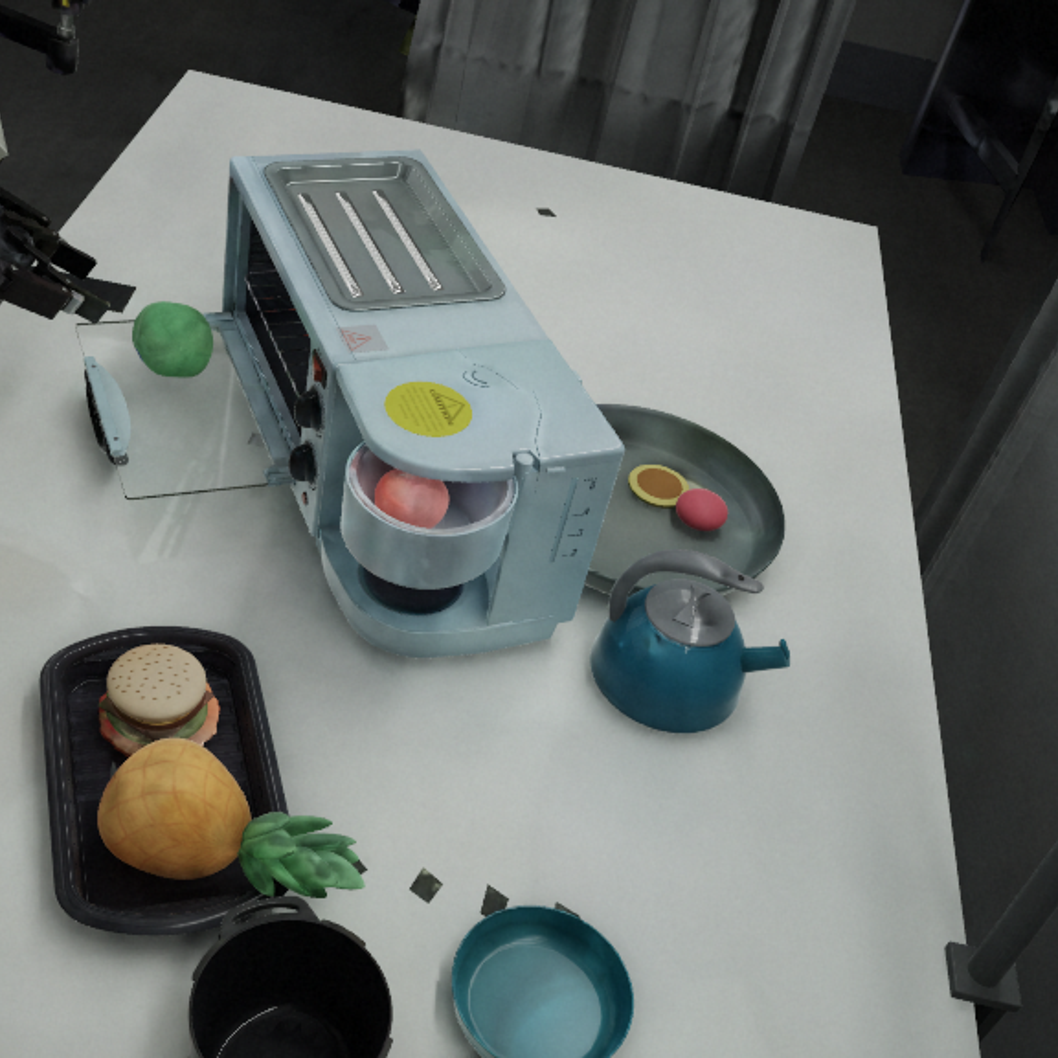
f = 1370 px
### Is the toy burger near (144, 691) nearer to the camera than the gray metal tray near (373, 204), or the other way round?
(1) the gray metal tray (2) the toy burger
2

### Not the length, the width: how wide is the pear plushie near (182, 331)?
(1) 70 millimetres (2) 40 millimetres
1

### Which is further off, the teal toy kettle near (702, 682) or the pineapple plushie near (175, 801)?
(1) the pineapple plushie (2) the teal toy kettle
2

